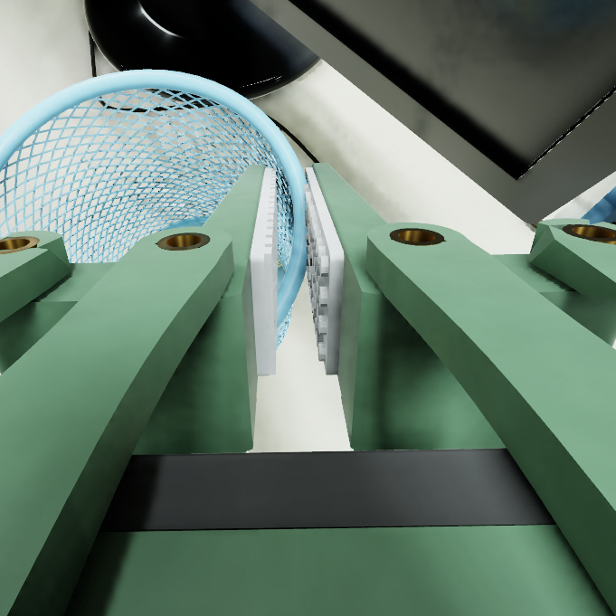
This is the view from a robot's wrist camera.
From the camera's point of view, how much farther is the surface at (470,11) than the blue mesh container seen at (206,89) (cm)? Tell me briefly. Roughly 3.6 cm.
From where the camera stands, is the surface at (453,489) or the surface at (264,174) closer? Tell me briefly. The surface at (453,489) is nearer the lens.
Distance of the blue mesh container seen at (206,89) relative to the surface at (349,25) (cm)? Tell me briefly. Somewhere around 11.7 cm.
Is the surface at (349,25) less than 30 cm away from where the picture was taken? Yes
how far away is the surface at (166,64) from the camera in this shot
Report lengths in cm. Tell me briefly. Somewhere near 28.7 cm.
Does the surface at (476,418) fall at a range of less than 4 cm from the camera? No
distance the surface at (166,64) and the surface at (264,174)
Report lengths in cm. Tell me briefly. Best guess: 24.4 cm.
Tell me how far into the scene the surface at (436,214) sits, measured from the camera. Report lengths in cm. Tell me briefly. 29.0 cm or so.
